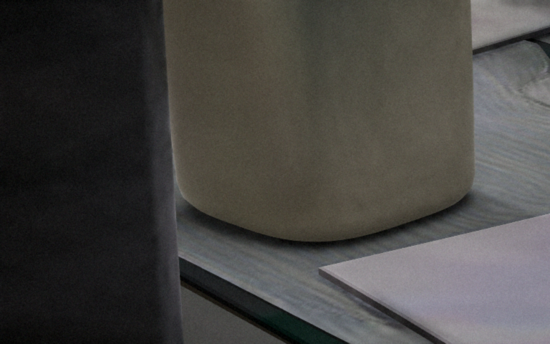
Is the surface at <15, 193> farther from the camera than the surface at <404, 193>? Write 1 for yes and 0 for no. 0
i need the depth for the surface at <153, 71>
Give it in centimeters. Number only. 59.1
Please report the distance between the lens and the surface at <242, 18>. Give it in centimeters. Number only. 81.5
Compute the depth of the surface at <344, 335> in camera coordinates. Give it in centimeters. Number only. 75.5
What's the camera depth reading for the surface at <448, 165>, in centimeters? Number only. 85.7
